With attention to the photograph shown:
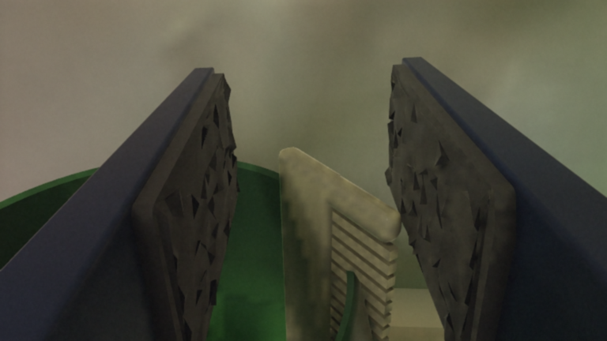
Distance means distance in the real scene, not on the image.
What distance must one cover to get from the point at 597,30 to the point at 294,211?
112mm

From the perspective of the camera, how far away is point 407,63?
0.085 meters

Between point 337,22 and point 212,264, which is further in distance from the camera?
point 337,22

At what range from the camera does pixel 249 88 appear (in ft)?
0.531

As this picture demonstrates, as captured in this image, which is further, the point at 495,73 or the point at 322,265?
the point at 495,73

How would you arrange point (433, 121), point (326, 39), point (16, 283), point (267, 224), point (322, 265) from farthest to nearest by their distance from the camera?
1. point (326, 39)
2. point (267, 224)
3. point (322, 265)
4. point (433, 121)
5. point (16, 283)

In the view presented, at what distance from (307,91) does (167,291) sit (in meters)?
0.120

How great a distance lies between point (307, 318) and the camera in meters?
0.100

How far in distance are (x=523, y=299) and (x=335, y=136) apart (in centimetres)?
12.7

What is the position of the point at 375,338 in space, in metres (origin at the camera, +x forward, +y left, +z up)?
(0.083, -0.013, -0.029)

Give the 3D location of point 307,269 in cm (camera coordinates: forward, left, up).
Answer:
(9.3, -0.1, -1.9)

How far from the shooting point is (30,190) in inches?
4.44

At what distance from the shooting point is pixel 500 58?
0.148 m

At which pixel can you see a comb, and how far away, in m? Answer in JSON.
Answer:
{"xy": [312, 222], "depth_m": 0.086}

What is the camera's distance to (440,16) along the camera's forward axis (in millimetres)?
143

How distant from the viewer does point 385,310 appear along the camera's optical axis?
78mm

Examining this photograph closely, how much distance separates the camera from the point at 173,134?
5.9cm

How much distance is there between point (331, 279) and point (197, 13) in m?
0.100
